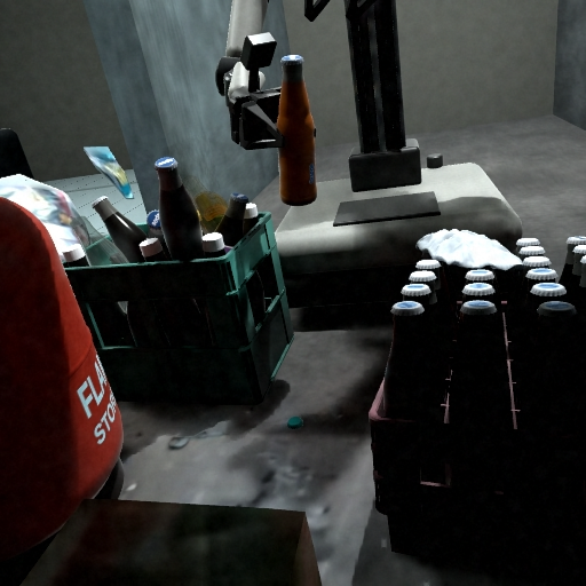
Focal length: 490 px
**Question:** distance the dark bottle at x=413, y=380 and the green crate at x=239, y=381
**Answer:** around 39.0 centimeters

**Question:** distance the small bottle at x=185, y=245 and the orange drink bottle at x=294, y=174
**Answer:** around 18.4 centimeters

**Question:** distance the surface at x=95, y=383 and the surface at x=222, y=473
**Answer:** around 21.0 centimeters

**Question:** distance the surface at x=10, y=251 and the surface at x=90, y=2
**Answer:** around 110.9 centimeters

**Question:** distance the surface at x=414, y=197 and the surface at x=358, y=452
**Answer:** around 55.6 centimeters

**Question:** What's the range from the camera to the surface at x=358, y=452?
**Answer:** around 66.8 centimeters

